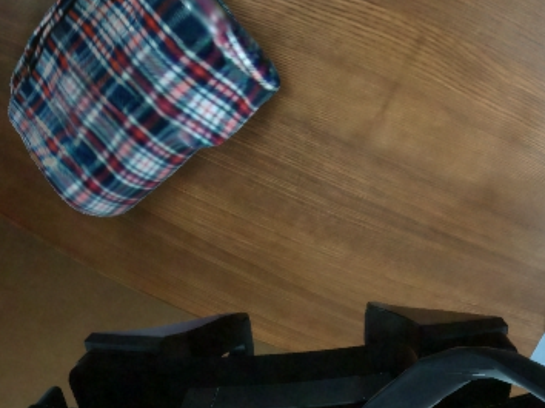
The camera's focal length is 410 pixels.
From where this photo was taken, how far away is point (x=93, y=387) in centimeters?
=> 7.5
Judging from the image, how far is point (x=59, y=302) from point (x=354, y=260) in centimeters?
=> 35.3
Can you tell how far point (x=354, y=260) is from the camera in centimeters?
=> 37.0
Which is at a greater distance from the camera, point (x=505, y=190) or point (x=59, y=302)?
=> point (x=59, y=302)
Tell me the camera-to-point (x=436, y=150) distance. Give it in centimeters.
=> 29.0
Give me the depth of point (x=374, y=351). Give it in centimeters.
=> 7.1
